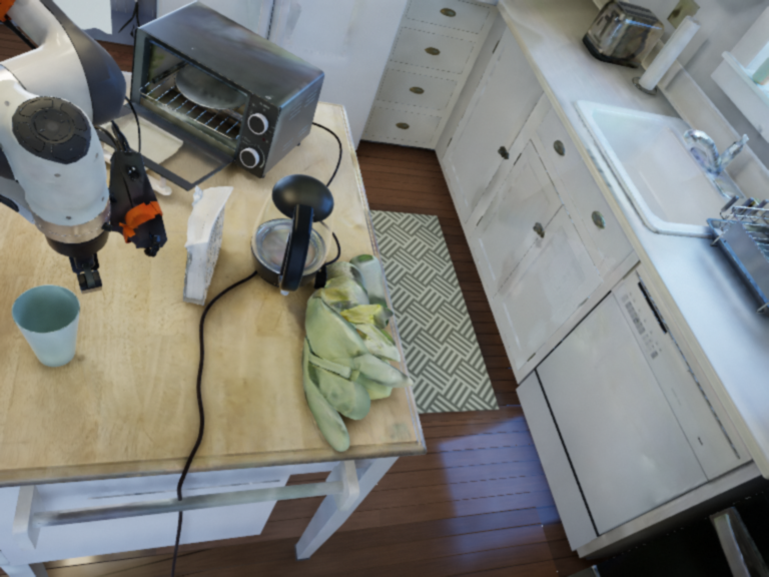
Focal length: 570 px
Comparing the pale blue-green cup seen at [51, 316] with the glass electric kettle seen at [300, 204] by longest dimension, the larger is the glass electric kettle.
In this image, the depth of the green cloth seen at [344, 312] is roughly one hundred twelve centimetres.
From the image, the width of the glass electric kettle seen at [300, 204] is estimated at fifteen centimetres.
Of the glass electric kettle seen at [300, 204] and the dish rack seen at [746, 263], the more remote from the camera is the dish rack.
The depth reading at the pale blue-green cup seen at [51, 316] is ninety-three centimetres.
